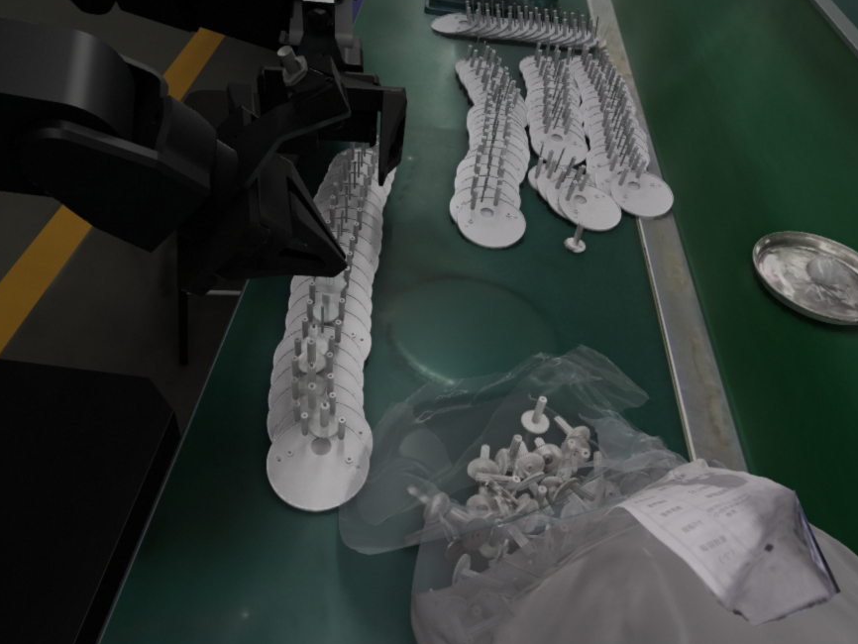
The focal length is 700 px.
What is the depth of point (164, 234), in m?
0.366
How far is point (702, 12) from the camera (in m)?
1.180
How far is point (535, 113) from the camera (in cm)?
81.2
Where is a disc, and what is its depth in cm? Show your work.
Location: (650, 197)
Edge pixels: (623, 171), (660, 215)
Apparent size = sqrt((660 - 623)^2 + (215 - 171)^2) = 57 px
True size ≈ 5.9 cm
Distance = focal length * true size / apparent size = 700 * 5.9 / 57 = 72.5 cm
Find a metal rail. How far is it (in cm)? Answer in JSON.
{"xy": [696, 400], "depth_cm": 53.8}
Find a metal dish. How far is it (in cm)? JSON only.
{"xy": [812, 272], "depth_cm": 67.6}
